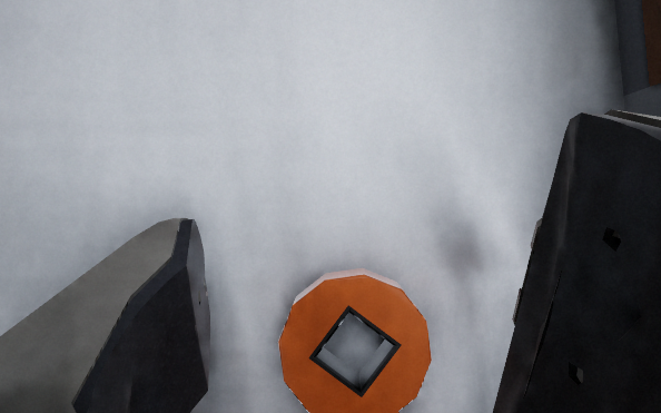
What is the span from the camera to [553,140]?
8.9 cm

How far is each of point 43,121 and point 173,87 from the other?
1.00 inches

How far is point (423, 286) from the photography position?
0.090 meters

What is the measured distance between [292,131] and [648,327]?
0.212 feet

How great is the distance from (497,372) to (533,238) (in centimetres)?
3.3

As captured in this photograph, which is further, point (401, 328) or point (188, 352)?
point (401, 328)

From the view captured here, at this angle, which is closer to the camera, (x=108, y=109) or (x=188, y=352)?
(x=188, y=352)

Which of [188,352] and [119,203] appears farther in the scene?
[119,203]

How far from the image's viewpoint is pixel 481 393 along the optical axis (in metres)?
0.090

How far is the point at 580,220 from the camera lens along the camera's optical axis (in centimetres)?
4.9

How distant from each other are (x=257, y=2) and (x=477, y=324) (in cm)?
7.4

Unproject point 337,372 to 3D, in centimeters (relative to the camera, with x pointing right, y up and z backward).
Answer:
(0.1, -2.9, -8.2)

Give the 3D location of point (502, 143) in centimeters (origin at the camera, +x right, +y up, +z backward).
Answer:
(3.2, 1.2, -8.9)

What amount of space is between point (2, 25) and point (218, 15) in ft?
0.133

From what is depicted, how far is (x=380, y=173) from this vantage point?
8.9cm

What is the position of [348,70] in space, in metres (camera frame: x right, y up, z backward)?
(0.003, 0.026, -0.089)

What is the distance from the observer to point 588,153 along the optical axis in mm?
46

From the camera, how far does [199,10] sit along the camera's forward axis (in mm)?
90

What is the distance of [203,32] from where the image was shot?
0.090m

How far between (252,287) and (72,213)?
3.7 cm

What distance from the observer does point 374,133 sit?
89 millimetres
